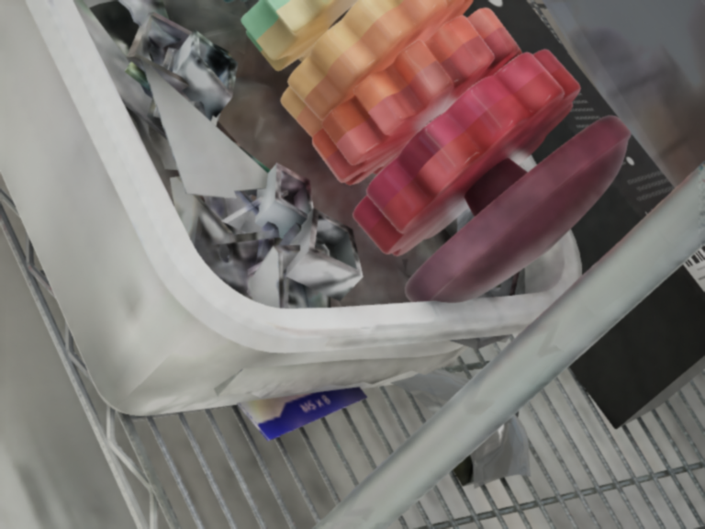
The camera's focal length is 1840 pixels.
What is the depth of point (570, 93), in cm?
100.6
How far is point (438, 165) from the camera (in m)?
0.960
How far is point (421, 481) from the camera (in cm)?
86.3
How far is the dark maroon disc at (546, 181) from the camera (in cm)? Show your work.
Physical size ≈ 14.1 cm
Opposite edges: (427, 301), (612, 115)
Apparent size = √((612 − 427)² + (301 − 115)²) = 262 px
Depth = focal length × physical size / apparent size = 1840 × 14.1 / 262 = 99.0 cm
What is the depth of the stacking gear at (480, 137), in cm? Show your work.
Physical size ≈ 14.2 cm
Opposite edges: (367, 235), (563, 67)
Apparent size = √((563 − 367)² + (235 − 67)²) = 258 px
Depth = focal length × physical size / apparent size = 1840 × 14.2 / 258 = 101.3 cm
